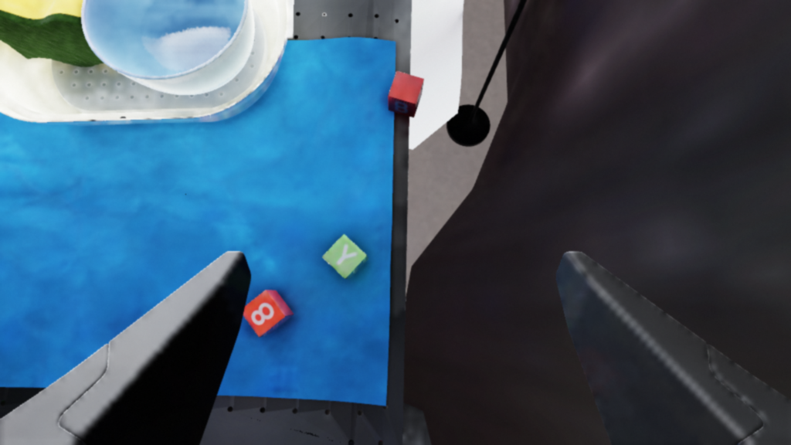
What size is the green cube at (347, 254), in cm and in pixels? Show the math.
Physical span ~ 2.9 cm
Edges: (334, 269), (356, 245)
Span in pixels = sqrt((356 - 334)**2 + (269 - 245)**2) = 33 px
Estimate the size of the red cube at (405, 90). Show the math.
Physical span ~ 4.0 cm
Edges: (399, 113), (410, 75)
Span in pixels = sqrt((410 - 399)**2 + (113 - 75)**2) = 40 px
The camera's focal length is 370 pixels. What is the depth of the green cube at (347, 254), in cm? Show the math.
Depth = focal length * physical span / span in pixels = 370 * 2.9 / 33 = 32.5 cm
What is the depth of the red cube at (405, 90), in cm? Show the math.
Depth = focal length * physical span / span in pixels = 370 * 4.0 / 40 = 37.0 cm
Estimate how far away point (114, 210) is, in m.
0.372
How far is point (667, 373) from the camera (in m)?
0.065
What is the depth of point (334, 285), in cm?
35.9
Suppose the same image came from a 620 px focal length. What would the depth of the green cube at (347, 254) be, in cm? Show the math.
Depth = focal length * physical span / span in pixels = 620 * 2.9 / 33 = 54.5 cm
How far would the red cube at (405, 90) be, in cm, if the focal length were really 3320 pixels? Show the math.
Depth = focal length * physical span / span in pixels = 3320 * 4.0 / 40 = 332.0 cm
